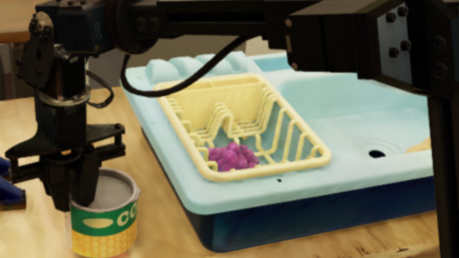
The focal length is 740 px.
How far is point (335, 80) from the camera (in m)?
0.846
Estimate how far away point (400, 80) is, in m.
0.352
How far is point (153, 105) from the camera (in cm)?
75.2
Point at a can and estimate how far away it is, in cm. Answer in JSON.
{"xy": [92, 240], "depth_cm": 63.9}
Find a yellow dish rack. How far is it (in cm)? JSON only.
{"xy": [232, 96], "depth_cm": 79.0}
